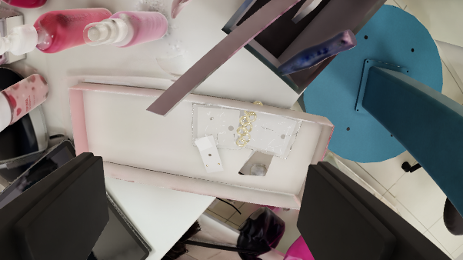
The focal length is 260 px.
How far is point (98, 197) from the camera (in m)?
0.071
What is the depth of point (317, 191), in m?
0.067
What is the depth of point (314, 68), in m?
0.131
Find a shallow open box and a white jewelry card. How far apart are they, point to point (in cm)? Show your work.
Shallow open box: at (94, 106), depth ≈ 32.7 cm
White jewelry card: at (223, 121), depth ≈ 30.8 cm
Gap in the image plane ≈ 17.3 cm
Depth gap = 32.7 − 30.8 = 1.9 cm
Total distance = √(gap in the image plane² + depth gap²) = √(17.3² + 1.9²) = 17.4 cm
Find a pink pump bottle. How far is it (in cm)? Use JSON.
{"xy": [150, 27], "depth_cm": 21.5}
